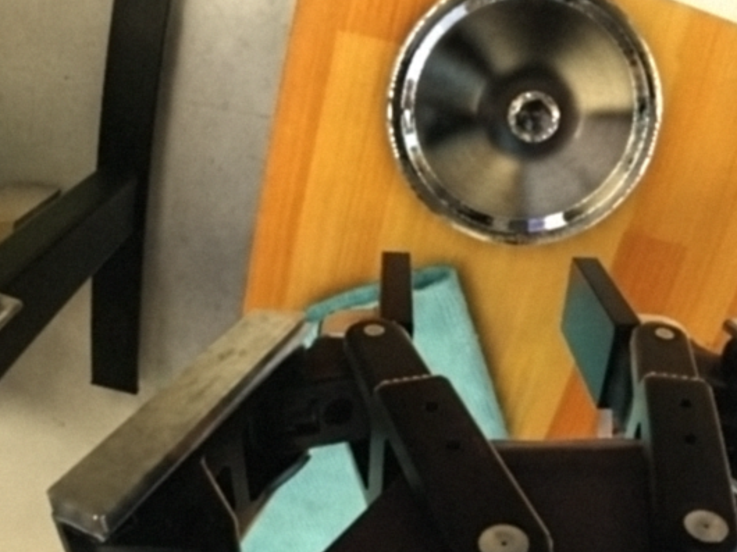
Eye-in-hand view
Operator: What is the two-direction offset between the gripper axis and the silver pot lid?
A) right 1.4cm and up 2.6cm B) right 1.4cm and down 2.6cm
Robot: A
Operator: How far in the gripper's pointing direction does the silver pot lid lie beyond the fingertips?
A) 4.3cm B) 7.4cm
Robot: B
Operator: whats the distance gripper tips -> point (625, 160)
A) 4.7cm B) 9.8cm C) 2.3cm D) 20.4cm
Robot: B
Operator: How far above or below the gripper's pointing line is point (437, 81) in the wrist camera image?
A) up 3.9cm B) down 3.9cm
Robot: A
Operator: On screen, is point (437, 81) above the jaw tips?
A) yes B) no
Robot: A
